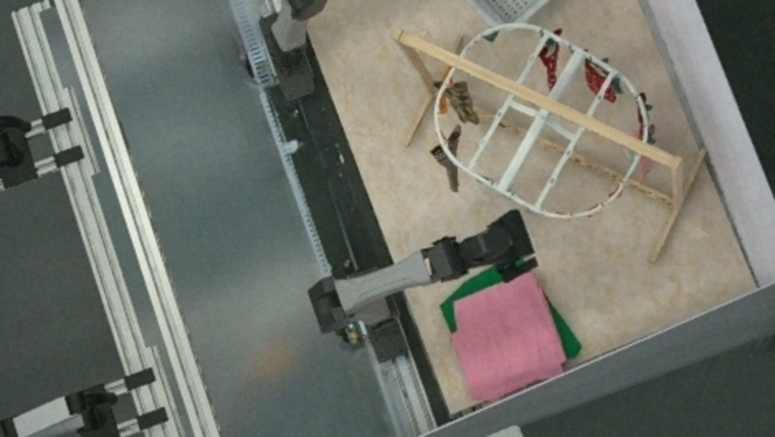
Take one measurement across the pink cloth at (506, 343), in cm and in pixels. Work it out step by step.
Actual size ≈ 22.4 cm
Edges: (486, 288), (523, 387)
Size in pixels = √((523 − 486)² + (387 − 288)²) = 106 px
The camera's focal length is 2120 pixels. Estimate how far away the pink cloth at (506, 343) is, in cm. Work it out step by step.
Distance from the camera = focal length × actual size ÷ size in pixels = 2120 × 22.4 ÷ 106 = 448.0 cm
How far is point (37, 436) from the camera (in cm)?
436.1
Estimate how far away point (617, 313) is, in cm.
454.3
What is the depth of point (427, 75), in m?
4.476
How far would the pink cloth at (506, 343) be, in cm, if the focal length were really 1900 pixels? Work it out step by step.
Distance from the camera = focal length × actual size ÷ size in pixels = 1900 × 22.4 ÷ 106 = 401.5 cm
